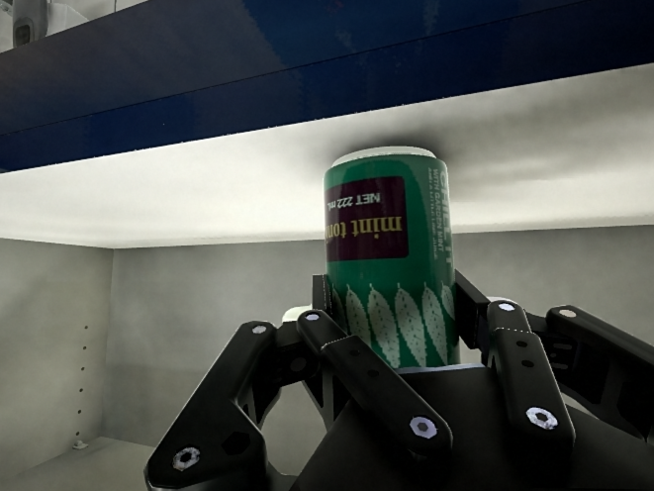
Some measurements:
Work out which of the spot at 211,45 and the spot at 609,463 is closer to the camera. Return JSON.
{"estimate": "spot at 609,463"}

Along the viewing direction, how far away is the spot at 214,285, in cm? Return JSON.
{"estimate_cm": 51.6}

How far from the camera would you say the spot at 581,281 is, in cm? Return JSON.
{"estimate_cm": 36.7}

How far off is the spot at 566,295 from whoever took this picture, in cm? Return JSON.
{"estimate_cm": 37.0}

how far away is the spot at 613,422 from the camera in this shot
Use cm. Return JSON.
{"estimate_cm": 10.4}

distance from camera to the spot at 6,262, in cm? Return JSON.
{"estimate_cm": 44.3}

